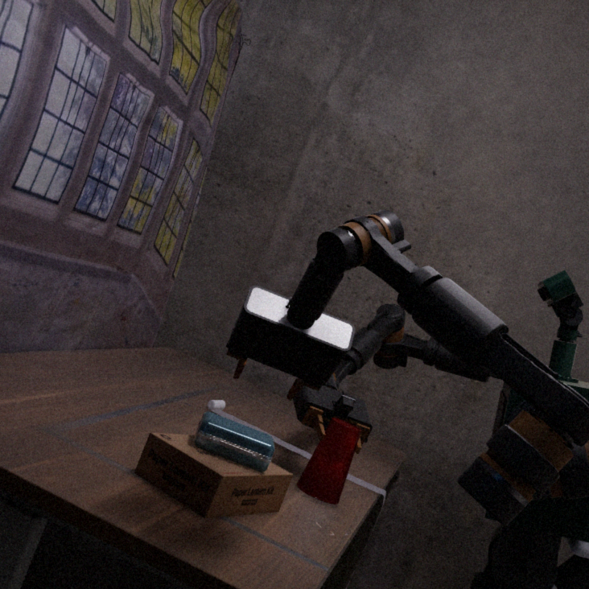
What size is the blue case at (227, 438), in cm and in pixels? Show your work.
True size ≈ 11.8 cm
Endpoints: (197, 427), (271, 456)
Size in pixels = √((271 - 197)² + (456 - 427)²) = 79 px
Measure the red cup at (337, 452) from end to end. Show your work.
True size ≈ 14.7 cm
Endpoints: (315, 498), (352, 424)
Size in pixels = √((352 - 315)² + (498 - 424)²) = 83 px
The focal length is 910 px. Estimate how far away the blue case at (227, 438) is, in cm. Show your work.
Distance = focal length · true size / size in pixels = 910 · 11.8 / 79 = 135.9 cm
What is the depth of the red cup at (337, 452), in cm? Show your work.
Distance = focal length · true size / size in pixels = 910 · 14.7 / 83 = 161.2 cm
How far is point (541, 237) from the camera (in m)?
2.423
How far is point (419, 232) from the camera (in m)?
2.497
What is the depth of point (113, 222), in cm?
193.2
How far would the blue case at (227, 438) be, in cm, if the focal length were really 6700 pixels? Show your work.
Distance = focal length · true size / size in pixels = 6700 · 11.8 / 79 = 1000.8 cm
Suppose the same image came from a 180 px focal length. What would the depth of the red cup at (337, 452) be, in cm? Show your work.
Distance = focal length · true size / size in pixels = 180 · 14.7 / 83 = 31.9 cm
